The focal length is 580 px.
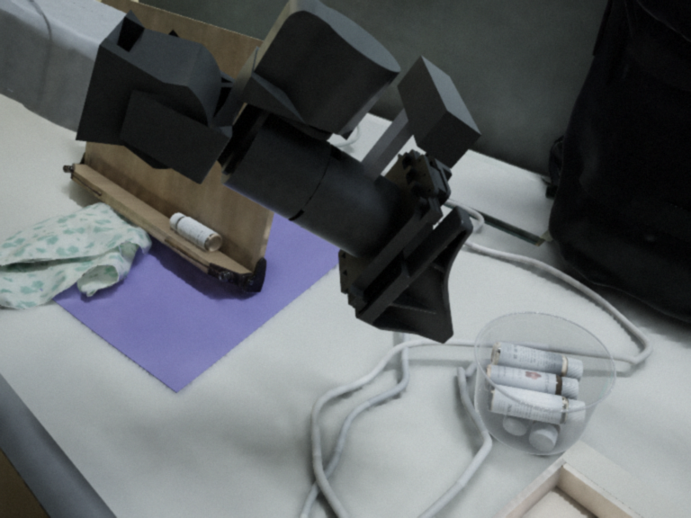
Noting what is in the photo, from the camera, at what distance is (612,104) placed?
0.657 metres

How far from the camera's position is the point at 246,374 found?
0.578 m

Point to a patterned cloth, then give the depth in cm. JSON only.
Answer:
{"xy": [37, 253], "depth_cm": 68.9}

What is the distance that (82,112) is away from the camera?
309 mm

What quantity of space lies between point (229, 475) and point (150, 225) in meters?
0.352

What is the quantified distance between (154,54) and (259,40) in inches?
12.50

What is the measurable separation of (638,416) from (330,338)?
302mm

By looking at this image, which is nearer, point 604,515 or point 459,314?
point 604,515

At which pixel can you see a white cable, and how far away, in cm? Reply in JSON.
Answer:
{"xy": [406, 379], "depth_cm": 55.2}

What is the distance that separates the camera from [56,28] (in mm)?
288

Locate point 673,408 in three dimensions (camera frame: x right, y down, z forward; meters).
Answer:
(0.305, 0.139, 0.542)

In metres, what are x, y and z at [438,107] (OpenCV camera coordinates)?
(0.051, -0.083, 0.317)

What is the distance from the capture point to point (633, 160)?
61.5 cm

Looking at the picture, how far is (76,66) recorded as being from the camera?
0.294 m

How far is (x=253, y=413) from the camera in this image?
0.540 m

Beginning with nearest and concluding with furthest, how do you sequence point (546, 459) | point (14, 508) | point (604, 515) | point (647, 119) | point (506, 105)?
point (604, 515) < point (546, 459) < point (647, 119) < point (506, 105) < point (14, 508)

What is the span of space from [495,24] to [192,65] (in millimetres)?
643

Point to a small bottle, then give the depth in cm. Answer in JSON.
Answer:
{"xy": [560, 365], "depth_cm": 51.8}

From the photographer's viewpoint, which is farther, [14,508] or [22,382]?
[14,508]

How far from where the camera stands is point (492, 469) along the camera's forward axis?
0.492 metres
